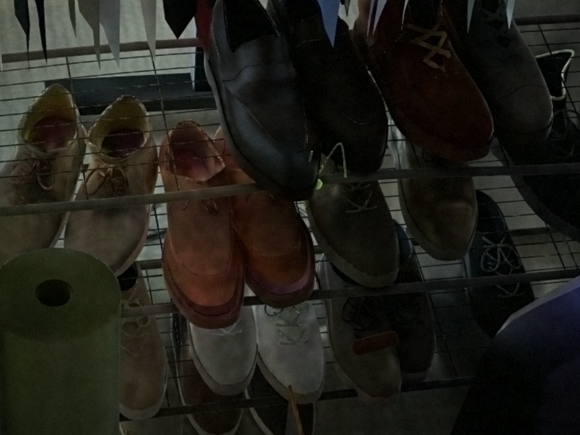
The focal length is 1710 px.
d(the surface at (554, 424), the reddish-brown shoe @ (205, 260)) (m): 0.48
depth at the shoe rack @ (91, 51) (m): 2.21
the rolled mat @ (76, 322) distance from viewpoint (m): 1.77
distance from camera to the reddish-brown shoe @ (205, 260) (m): 2.16
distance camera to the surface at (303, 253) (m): 2.22
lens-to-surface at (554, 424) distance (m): 2.09
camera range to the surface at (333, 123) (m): 2.07
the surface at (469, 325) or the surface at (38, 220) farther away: surface at (469, 325)
